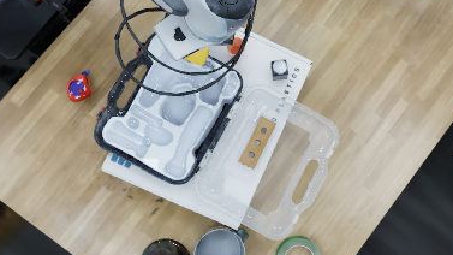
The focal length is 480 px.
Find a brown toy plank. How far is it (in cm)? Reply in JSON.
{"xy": [262, 140], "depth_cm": 107.8}
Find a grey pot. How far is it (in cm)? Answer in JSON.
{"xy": [218, 249], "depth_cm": 117.1}
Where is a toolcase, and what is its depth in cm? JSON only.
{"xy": [258, 212], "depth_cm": 107.8}
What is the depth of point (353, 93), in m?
1.243
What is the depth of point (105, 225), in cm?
114.6
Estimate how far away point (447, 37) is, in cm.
128.5
